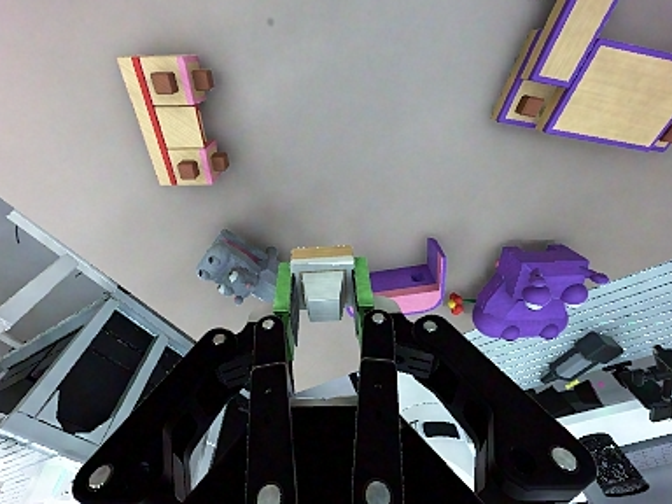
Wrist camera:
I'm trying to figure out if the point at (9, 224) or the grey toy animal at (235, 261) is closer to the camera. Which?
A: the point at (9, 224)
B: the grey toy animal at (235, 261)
B: the grey toy animal at (235, 261)
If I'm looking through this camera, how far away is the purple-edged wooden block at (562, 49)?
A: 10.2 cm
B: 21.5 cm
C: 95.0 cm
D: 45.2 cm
B: 21.5 cm
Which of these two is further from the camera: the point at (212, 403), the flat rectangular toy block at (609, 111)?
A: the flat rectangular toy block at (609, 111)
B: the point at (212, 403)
A: the flat rectangular toy block at (609, 111)
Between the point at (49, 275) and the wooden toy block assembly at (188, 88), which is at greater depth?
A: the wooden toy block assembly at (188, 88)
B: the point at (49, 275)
B: the point at (49, 275)
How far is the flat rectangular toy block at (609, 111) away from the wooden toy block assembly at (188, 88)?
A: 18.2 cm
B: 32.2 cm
B: 32.2 cm
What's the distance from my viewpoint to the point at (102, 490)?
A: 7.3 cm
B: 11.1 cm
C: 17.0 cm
A: 7.3 cm
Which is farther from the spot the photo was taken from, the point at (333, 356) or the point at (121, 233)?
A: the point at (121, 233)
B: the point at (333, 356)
B: the point at (333, 356)
